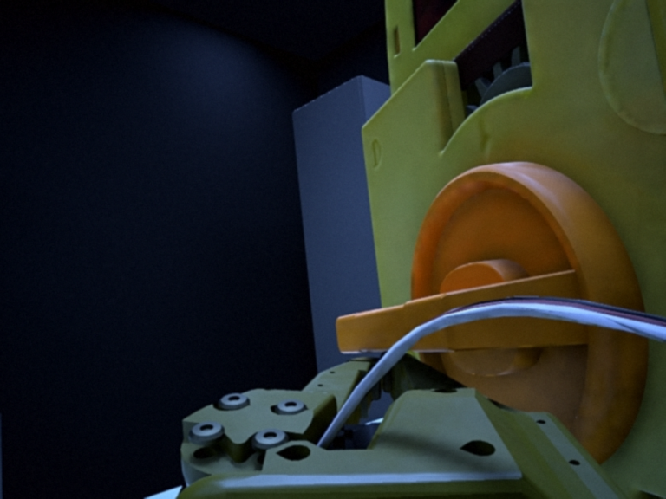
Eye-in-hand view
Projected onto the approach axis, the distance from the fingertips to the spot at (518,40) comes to 1.8 cm.
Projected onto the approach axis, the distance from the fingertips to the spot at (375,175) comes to 9.2 cm.
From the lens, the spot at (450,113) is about 19.2 cm away.
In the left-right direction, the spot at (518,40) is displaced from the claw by 5.8 cm to the right.
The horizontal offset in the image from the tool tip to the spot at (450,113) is 4.3 cm to the right.
